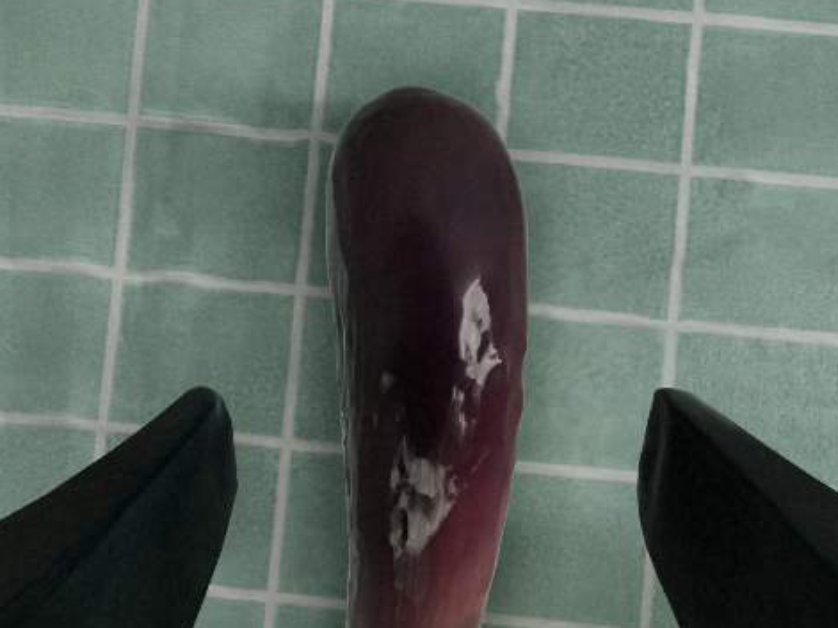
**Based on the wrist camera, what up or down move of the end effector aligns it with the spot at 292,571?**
down: 2.6 inches

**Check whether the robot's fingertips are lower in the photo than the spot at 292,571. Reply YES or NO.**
NO

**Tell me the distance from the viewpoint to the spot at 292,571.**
7.0 inches

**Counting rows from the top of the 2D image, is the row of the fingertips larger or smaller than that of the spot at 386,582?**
smaller

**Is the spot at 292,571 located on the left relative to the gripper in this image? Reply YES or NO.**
YES

